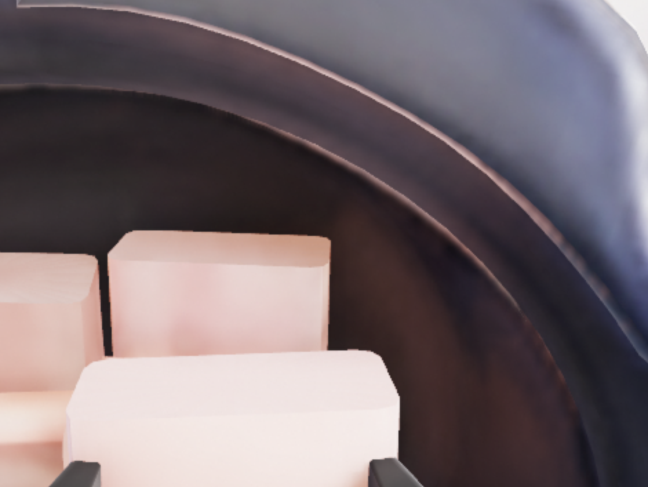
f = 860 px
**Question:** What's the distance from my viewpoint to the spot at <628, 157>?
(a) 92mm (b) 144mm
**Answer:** (a) 92mm

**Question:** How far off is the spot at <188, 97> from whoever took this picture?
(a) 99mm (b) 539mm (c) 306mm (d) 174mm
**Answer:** (a) 99mm

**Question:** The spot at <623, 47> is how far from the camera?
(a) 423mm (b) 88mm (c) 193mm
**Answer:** (b) 88mm

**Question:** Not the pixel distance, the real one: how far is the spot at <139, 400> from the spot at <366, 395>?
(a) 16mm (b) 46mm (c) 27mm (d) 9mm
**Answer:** (c) 27mm

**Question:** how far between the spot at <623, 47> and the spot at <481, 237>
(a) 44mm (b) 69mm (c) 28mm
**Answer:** (c) 28mm

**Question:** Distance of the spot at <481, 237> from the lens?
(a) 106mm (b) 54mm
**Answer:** (a) 106mm

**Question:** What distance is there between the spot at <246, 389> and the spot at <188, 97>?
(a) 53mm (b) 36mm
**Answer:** (b) 36mm

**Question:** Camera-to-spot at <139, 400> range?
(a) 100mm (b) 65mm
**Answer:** (a) 100mm

